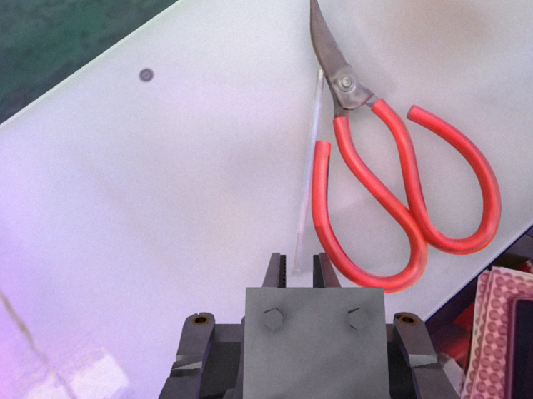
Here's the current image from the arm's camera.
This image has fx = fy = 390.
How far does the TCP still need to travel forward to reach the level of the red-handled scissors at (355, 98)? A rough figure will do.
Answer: Roughly 4 centimeters.
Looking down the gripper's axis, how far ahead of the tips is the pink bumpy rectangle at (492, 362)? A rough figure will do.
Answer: Roughly 23 centimeters.
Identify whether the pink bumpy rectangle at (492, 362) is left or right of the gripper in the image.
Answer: Right.
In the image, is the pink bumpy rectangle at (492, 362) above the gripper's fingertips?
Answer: No.
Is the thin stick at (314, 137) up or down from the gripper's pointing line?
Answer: Up.
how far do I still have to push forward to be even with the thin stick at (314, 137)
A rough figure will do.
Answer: Roughly 4 centimeters.
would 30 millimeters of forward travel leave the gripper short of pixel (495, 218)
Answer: No.
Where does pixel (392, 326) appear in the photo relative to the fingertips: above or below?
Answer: Below.
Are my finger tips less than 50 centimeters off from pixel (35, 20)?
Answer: Yes.
